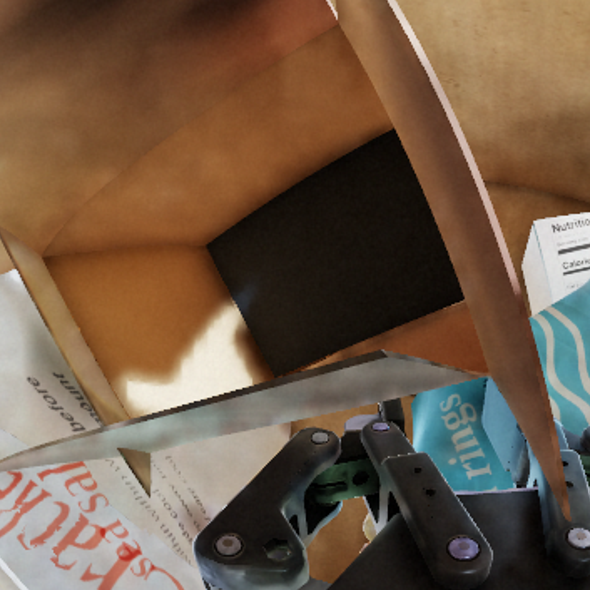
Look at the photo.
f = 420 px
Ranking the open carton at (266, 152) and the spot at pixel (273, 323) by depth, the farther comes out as the spot at pixel (273, 323).
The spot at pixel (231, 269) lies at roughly 0.232 metres from the camera.
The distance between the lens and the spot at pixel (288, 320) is 0.226 metres.
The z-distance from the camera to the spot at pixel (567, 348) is 0.159 metres.
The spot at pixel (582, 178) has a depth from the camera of 0.258 metres.
